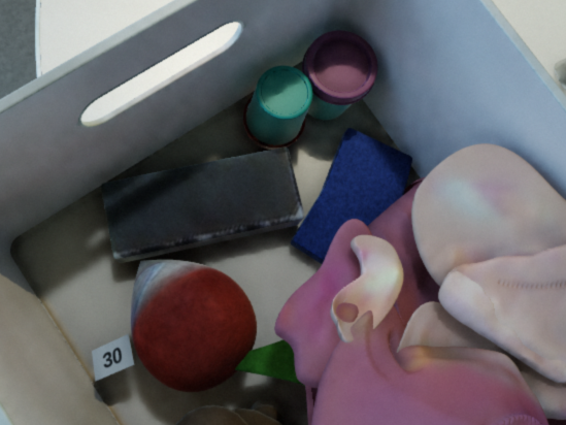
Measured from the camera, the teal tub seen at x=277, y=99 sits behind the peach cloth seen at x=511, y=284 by 6.8 cm.
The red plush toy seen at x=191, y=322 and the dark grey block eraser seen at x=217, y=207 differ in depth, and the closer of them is the red plush toy.
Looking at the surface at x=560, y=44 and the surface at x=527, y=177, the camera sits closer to the surface at x=527, y=177.
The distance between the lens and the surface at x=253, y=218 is 41.5 cm.
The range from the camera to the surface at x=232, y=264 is 43.5 cm.
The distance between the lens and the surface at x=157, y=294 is 36.4 cm.
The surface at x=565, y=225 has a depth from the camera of 34.1 cm.
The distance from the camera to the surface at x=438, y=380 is 30.9 cm.
